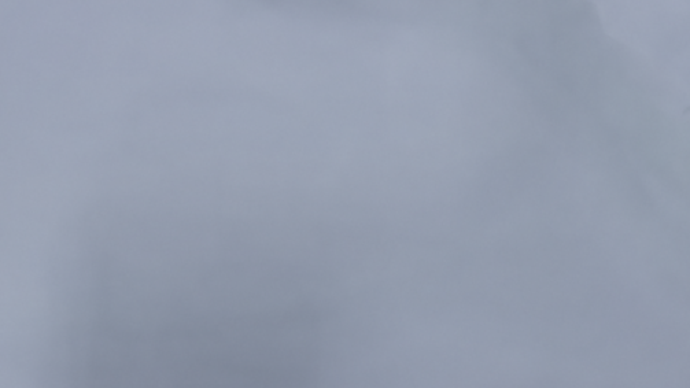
Quick one: depth of the point at (x=403, y=150)? Use centimeters.
Answer: 13.3
Compared with the point at (x=95, y=73), is the point at (x=505, y=314) closer to the camera?
Answer: yes
distance from camera to the point at (x=609, y=277)? Use centimeters.
Answer: 12.1
How far from the camera would you say the point at (x=332, y=361) is? Use centimeters.
Answer: 13.1
Checking: how far is the point at (x=376, y=155) from my camera right now? Use centimeters.
Answer: 13.4
